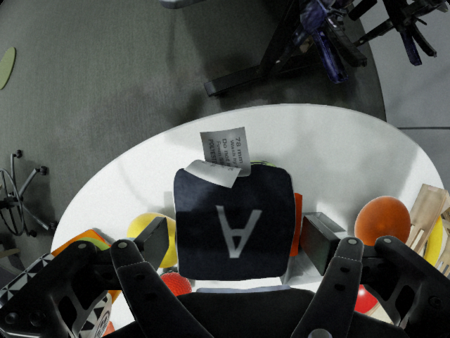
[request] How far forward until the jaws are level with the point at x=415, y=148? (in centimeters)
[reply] 6.4 cm.
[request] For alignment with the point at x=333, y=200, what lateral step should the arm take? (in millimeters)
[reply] Right 116 mm.
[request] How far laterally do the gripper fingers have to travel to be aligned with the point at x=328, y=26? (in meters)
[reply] Right 0.118 m.
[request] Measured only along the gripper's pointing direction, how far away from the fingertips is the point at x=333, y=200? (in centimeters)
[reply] 6.4 cm.
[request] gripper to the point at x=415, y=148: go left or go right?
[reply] Right.
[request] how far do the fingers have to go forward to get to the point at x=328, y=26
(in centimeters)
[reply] 6.3 cm.
